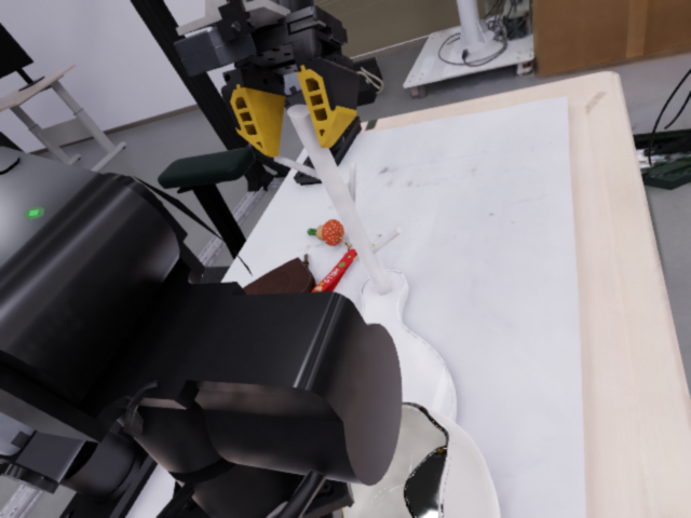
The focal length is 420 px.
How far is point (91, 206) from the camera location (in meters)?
0.143

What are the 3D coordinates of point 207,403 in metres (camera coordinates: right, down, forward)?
(-0.049, 0.051, 0.151)

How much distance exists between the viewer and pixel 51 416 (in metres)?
0.131

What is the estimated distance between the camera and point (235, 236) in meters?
1.029

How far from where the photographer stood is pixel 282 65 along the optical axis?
379 millimetres

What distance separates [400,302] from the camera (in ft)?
1.620

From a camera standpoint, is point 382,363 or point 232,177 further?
point 232,177

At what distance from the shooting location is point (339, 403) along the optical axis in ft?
0.427

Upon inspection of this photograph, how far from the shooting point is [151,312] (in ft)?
0.572

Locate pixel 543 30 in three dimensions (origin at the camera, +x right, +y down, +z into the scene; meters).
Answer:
(0.857, -0.987, 1.830)

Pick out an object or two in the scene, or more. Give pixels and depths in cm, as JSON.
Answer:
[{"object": "mushroom keychain", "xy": [337, 229], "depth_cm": 61.9}]

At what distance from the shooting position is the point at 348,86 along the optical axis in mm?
348

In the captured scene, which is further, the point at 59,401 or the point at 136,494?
the point at 136,494

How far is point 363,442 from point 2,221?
0.136 m

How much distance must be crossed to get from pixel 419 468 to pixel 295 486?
74mm

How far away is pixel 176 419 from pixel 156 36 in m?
1.960

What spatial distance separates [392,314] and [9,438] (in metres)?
0.364

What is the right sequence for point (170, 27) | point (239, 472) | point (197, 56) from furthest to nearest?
1. point (170, 27)
2. point (197, 56)
3. point (239, 472)
